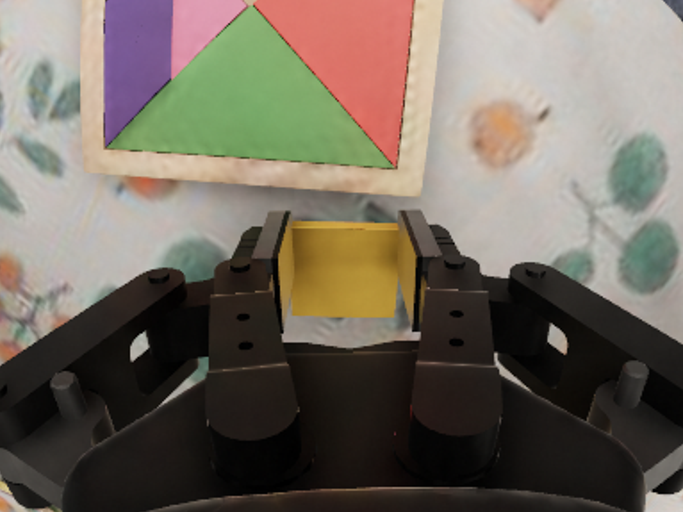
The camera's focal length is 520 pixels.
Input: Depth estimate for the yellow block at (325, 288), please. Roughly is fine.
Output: about 17 centimeters
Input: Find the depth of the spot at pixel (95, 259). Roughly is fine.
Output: about 19 centimeters
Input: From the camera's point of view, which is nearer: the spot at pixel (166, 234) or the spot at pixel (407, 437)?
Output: the spot at pixel (407, 437)
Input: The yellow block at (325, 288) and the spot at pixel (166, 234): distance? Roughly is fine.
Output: about 6 centimeters
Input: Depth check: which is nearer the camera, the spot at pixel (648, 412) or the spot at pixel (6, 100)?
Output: the spot at pixel (648, 412)
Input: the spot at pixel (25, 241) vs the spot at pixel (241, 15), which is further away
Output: the spot at pixel (25, 241)
